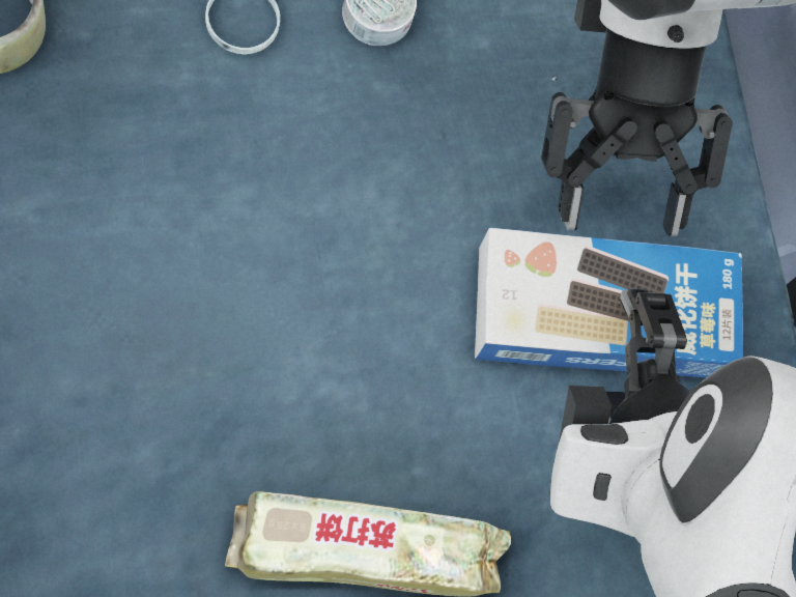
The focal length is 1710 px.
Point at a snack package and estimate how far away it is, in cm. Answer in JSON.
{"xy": [266, 550], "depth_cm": 125.2}
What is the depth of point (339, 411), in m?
1.341
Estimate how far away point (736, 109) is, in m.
1.494
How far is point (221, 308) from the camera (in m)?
1.345
